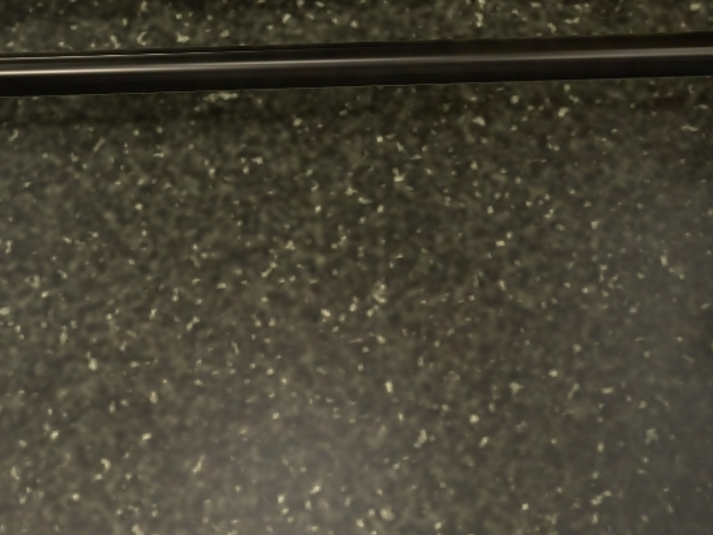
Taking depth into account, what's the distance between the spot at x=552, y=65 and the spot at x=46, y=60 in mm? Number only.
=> 266
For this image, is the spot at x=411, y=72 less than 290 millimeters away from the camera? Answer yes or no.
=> No.
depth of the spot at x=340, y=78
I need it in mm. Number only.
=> 619
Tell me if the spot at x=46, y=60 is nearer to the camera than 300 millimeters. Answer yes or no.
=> No.
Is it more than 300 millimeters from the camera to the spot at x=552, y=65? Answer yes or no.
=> Yes.
